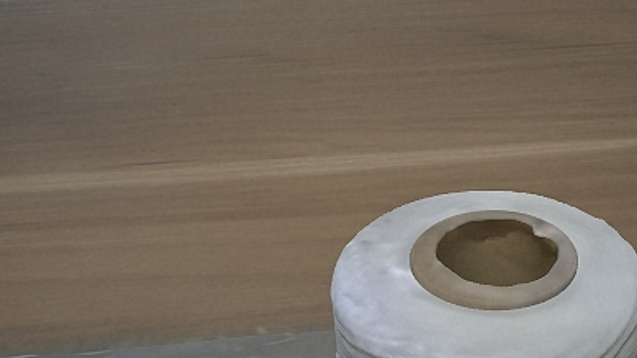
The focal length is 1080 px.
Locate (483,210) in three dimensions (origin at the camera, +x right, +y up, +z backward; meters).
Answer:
(0.027, -0.005, -0.178)

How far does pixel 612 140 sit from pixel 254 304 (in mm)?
153

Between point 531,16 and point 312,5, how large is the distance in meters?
0.101

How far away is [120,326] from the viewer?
317 mm

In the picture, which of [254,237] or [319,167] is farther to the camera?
[319,167]

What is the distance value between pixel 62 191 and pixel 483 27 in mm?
202

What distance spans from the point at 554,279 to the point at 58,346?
0.189 m

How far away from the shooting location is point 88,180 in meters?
0.387

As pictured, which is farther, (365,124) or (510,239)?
(365,124)

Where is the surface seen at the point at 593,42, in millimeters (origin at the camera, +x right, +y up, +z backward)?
(118, 59, -462)

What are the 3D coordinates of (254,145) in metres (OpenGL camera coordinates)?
(-0.024, 0.012, -0.402)

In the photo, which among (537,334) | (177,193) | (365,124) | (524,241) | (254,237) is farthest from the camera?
(365,124)

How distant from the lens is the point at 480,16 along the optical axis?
0.490m

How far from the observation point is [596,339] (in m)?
0.153

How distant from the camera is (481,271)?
0.184 meters

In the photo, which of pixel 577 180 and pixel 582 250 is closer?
pixel 582 250

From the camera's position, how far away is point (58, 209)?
14.67 inches

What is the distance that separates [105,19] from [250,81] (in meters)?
0.098

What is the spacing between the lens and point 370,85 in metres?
0.438

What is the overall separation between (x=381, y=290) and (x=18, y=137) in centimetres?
28.2

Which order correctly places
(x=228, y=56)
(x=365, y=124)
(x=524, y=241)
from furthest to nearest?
1. (x=228, y=56)
2. (x=365, y=124)
3. (x=524, y=241)

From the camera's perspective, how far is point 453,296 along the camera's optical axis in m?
0.160

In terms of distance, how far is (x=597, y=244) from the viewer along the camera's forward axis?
0.560 feet
